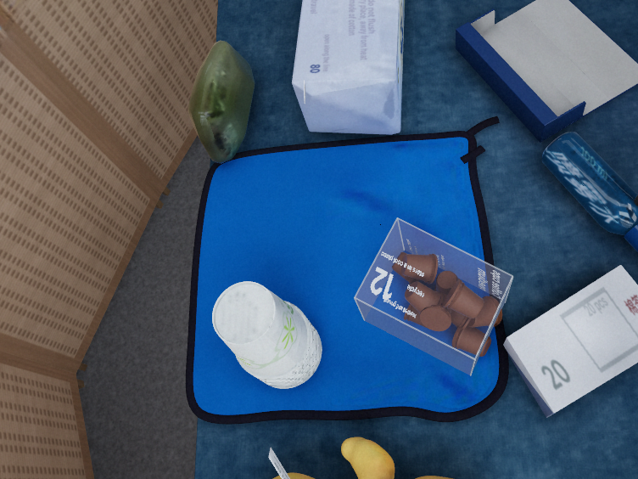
The point at (481, 64) and the blue bottle at (578, 172) sit about 171mm from each other.
From the lens, the pale lavender pack at (349, 98) is about 601mm away.
Comparing the yellow animal toy at (361, 457) and the blue bottle at (578, 172), the more distant object is the blue bottle.
Measured from the camera, the point at (481, 64) is 663mm away.
In camera coordinates, the point at (247, 317) has a depth of 474mm.
The distance from the camera to the point at (612, 308) is 528mm.
Between the point at (313, 438) and the point at (113, 466), the nearer to the camera turns out to be the point at (313, 438).
Comparing the point at (129, 444) with the point at (384, 173), the nearer to the camera is the point at (384, 173).
